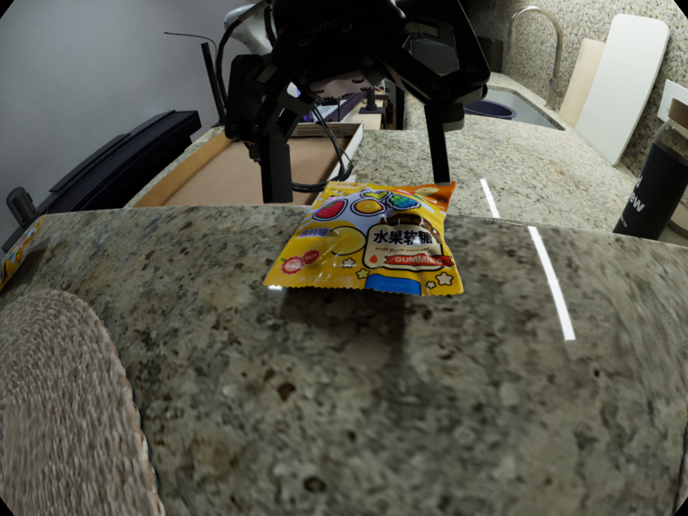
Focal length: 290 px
Kindly provide the distance between the cutting board at (606, 109) and the multicoloured sachet at (16, 262). Measure in inches. 45.1 inches.
Kindly provide the distance between the spot at pixel (238, 493) and the yellow sachet at (408, 251). Measure in inches. 4.8 inches.
Kindly provide the distance between the spot at pixel (109, 302) and the spot at pixel (346, 24). Measure in inches. 8.5 inches.
Kindly provide the distance between the spot at pixel (408, 174) and the spot at pixel (443, 411). Measure in inches. 15.8 inches.
Kindly provide the distance between the spot at pixel (538, 5) and the spot at pixel (251, 338). Measure in inches. 60.7 inches.
4 inches: is the multicoloured sachet at (16, 262) farther than that from the camera? Yes.
The yellow sachet at (408, 251) is how far from the camera, in inches? 5.0 inches.
